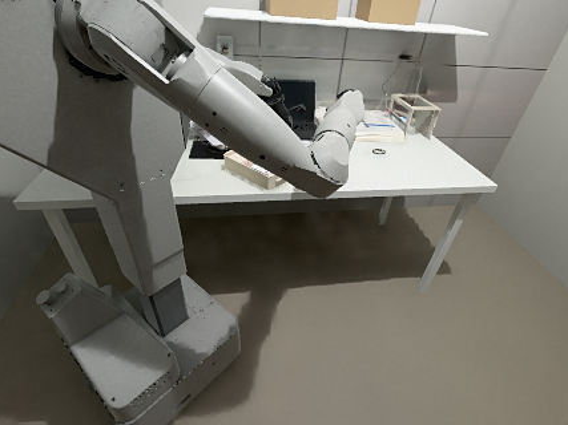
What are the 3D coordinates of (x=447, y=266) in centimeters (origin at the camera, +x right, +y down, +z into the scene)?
(105.1, 34.4, 192.6)

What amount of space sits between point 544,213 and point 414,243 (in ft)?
2.780

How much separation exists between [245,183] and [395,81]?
123.0 cm

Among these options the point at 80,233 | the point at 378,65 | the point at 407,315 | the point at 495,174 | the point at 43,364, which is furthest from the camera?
the point at 495,174

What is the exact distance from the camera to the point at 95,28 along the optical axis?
0.484 meters

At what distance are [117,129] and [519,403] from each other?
181.5 cm

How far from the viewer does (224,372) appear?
4.416ft

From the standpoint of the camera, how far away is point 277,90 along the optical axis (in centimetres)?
121.5

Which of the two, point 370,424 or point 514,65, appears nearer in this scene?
point 370,424

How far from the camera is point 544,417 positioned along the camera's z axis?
1.244 meters

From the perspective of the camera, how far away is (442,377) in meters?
1.361

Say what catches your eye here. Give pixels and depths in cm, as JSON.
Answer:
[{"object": "cream open box", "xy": [237, 168], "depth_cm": 119.7}]

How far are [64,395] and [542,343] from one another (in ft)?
7.236

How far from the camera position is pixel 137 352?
3.261ft

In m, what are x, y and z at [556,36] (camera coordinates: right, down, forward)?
(1.634, -1.055, 1.774)

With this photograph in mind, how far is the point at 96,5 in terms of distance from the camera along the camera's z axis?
20.29 inches

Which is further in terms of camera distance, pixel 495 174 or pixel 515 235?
pixel 495 174

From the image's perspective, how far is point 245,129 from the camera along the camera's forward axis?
1.829ft
